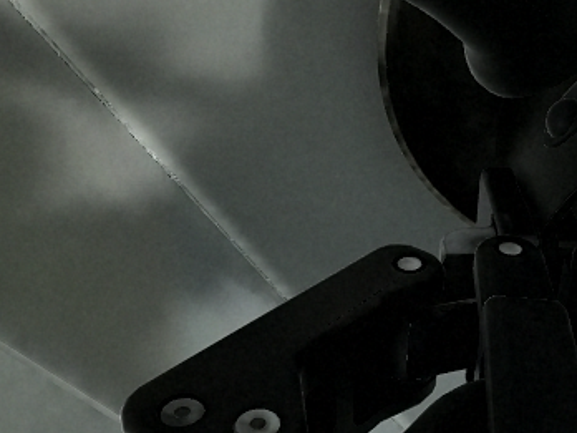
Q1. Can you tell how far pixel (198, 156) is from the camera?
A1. 0.293 metres

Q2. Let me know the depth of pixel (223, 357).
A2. 0.097 metres

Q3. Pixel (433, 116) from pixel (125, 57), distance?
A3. 0.111 metres

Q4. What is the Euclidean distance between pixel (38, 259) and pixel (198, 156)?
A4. 0.085 metres

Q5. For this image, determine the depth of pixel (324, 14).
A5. 0.235 metres

